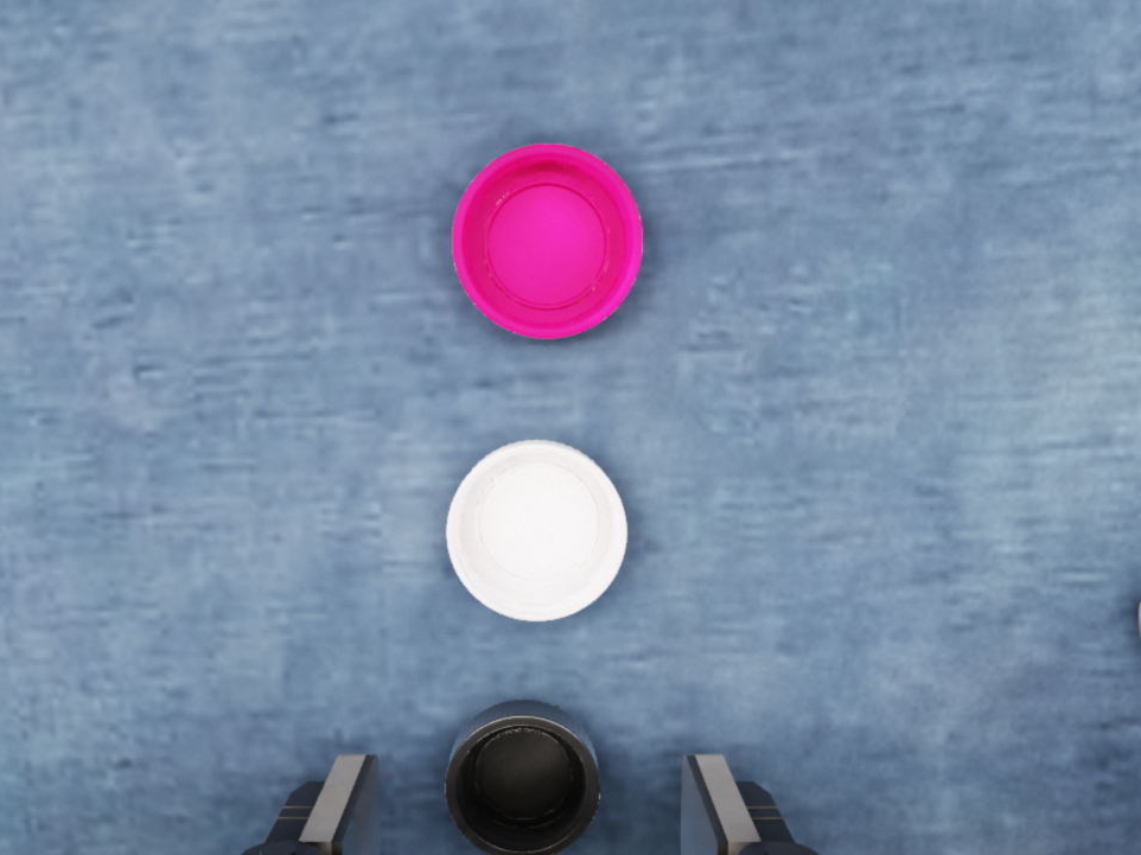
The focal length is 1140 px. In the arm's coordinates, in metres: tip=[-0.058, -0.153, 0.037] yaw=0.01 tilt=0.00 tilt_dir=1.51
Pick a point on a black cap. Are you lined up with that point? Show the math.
Black cap: pixel (539, 752)
Going straight down, the gripper lands at: (530, 771)
Gap right in the image ≈ 0.002 m
Gap up in the image ≈ 0.005 m
Image right, in the arm's axes = (cos(yaw), sin(yaw)) = (cos(0.01), sin(0.01)) = (1.000, 0.010)
Image up, in the arm's axes = (-sin(yaw), cos(yaw)) = (-0.010, 1.000)
Move = gap right × image right + gap up × image up = 0.002 × (1.000, 0.010) + 0.005 × (-0.010, 1.000) = (0.002, 0.005) m
New position = tip + move = (-0.058, -0.153) + (0.002, 0.005) = (-0.056, -0.148) m
Length of the move = √(0.002² + 0.005²) = 0.005 m
Lined up (within 0.02 m)? 0.005 < 0.02, so yes
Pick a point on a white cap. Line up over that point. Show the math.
White cap: pixel (505, 538)
Going straight down, the gripper lands at: (530, 771)
Gap right in the image ≈ -0.005 m
Gap up in the image ≈ 0.047 m
Image right, in the arm's axes = (cos(yaw), sin(yaw)) = (cos(0.01), sin(0.01)) = (1.000, 0.010)
Image up, in the arm's axes = (-sin(yaw), cos(yaw)) = (-0.010, 1.000)
Move = gap right × image right + gap up × image up = -0.005 × (1.000, 0.010) + 0.047 × (-0.010, 1.000) = (-0.005, 0.047) m
New position = tip + move = (-0.058, -0.153) + (-0.005, 0.047) = (-0.063, -0.106) m
Length of the move = √((-0.005)² + 0.047²) = 0.047 m
Lined up before the move (within 0.02 m)? 0.047 ≥ 0.02, so no
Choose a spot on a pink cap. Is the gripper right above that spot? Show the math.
Pink cap: pixel (547, 246)
Going straight down, the gripper lands at: (530, 771)
Gap right in the image ≈ 0.004 m
Gap up in the image ≈ 0.101 m
Image right, in the arm's axes = (cos(yaw), sin(yaw)) = (cos(0.01), sin(0.01)) = (1.000, 0.010)
Image up, in the arm's axes = (-sin(yaw), cos(yaw)) = (-0.010, 1.000)
Move = gap right × image right + gap up × image up = 0.004 × (1.000, 0.010) + 0.101 × (-0.010, 1.000) = (0.003, 0.101) m
New position = tip + move = (-0.058, -0.153) + (0.003, 0.101) = (-0.055, -0.052) m
Length of the move = √(0.003² + 0.101²) = 0.101 m
Lined up (within 0.02 m)? 0.101 ≥ 0.02, so no
